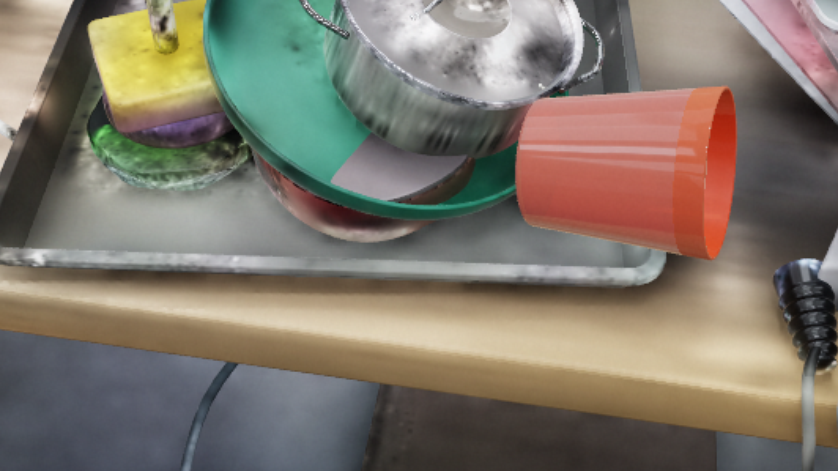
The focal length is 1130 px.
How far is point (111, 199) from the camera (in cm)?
55.8
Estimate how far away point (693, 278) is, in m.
0.531
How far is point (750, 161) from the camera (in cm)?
58.7
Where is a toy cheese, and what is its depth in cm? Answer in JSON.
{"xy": [163, 74], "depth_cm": 54.1}
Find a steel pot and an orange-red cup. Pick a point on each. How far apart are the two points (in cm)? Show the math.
Steel pot: at (375, 103), depth ≈ 51.9 cm
Orange-red cup: at (583, 175), depth ≈ 47.8 cm
Gap in the image plane ≈ 9.7 cm
Depth gap = 51.9 - 47.8 = 4.1 cm
Straight-line distance = √(gap in the image plane² + depth gap²) = √(9.7² + 4.1²) = 10.5 cm
